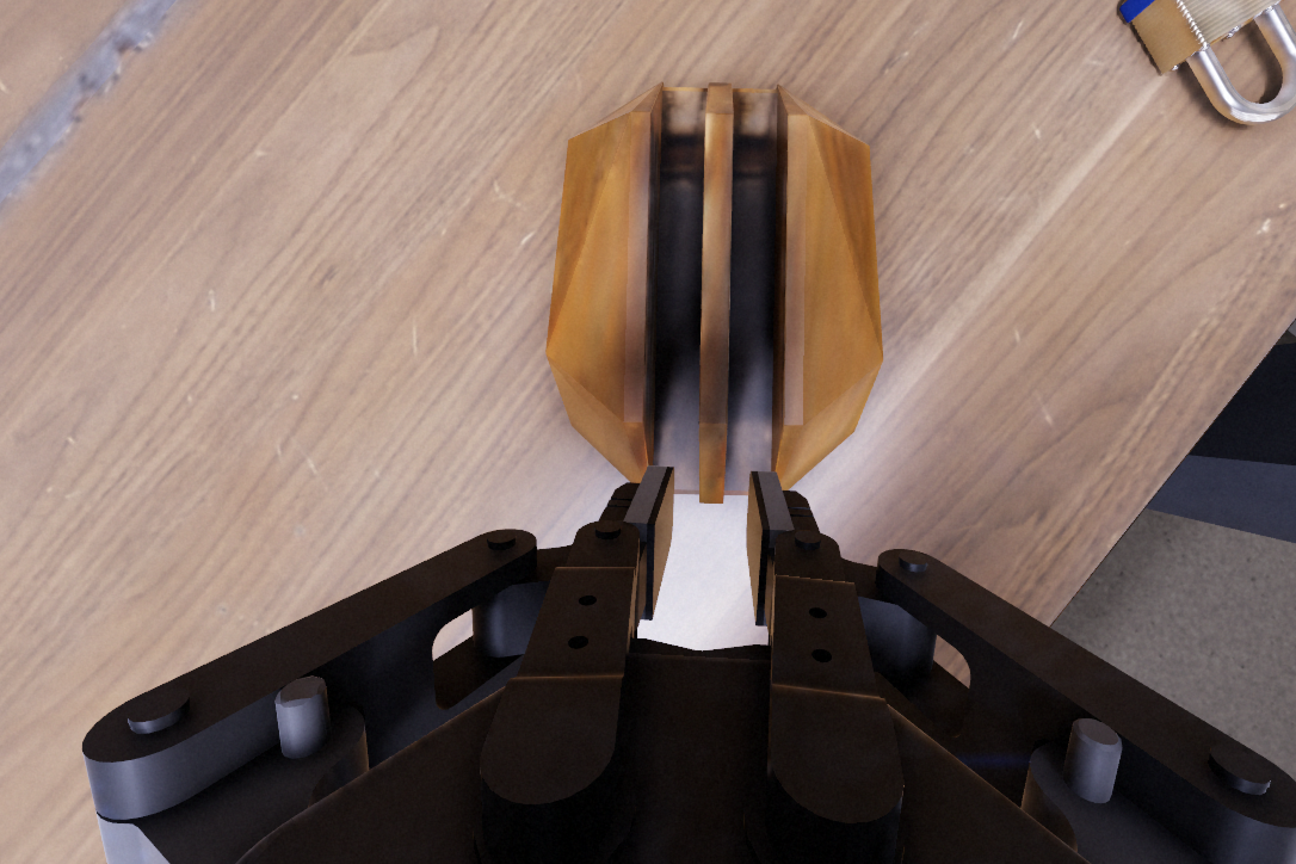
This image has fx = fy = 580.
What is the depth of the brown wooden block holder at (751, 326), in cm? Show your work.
Physical size ≈ 16.6 cm
Opposite edges: (711, 503), (719, 82)
Size in pixels = sqrt((719 - 711)^2 + (503 - 82)^2) = 421 px
Distance from the camera = focal length * physical size / size in pixels = 580 * 16.6 / 421 = 22.9 cm
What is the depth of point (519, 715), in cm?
5.7
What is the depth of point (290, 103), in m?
0.253
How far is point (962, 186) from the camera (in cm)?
25.2
